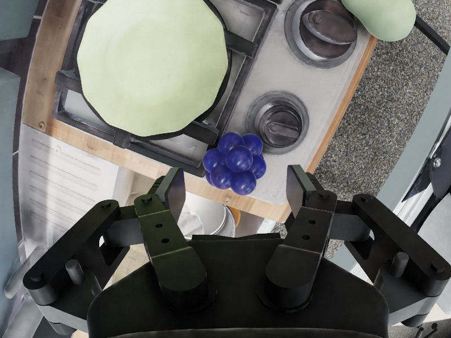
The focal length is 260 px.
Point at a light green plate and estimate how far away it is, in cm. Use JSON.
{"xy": [128, 66], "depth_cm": 14.9}
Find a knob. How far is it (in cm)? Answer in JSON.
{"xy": [317, 37], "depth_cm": 15.9}
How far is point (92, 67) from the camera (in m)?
0.143
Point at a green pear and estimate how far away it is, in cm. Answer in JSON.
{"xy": [392, 15], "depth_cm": 12.9}
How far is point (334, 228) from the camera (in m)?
0.106
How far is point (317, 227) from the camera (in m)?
0.079
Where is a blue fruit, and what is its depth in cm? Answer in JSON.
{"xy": [235, 151], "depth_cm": 16.1}
